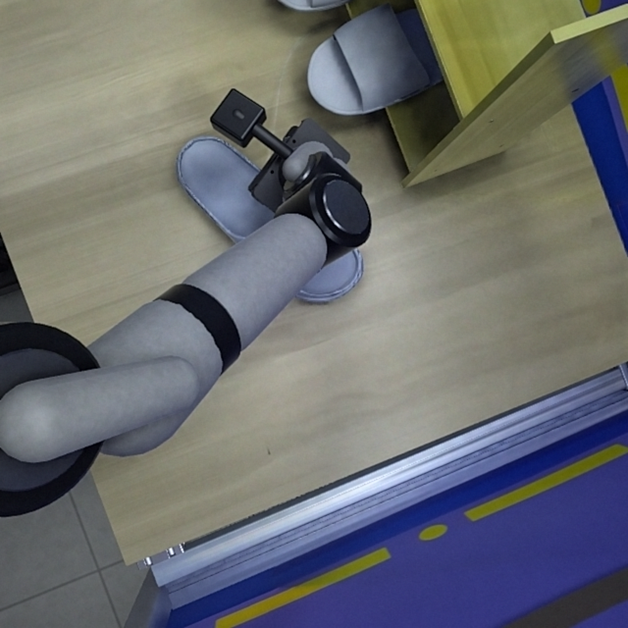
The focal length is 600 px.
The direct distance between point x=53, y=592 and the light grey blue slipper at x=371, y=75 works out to 54.8 inches.
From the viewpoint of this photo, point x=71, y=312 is 29.2 inches away.
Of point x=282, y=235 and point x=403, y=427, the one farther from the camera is point x=403, y=427.
